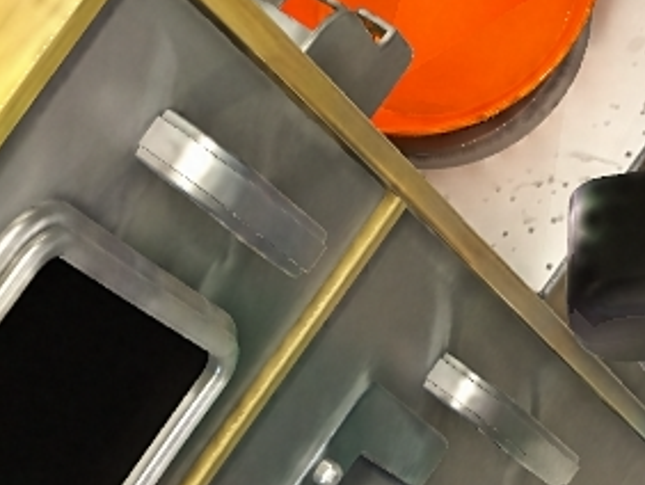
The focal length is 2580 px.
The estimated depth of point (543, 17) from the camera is 112.9 cm.
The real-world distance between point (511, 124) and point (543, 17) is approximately 4.9 cm.
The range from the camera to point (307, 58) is 83.3 cm.
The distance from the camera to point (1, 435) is 81.6 cm.
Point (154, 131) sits 78.9 cm from the camera.
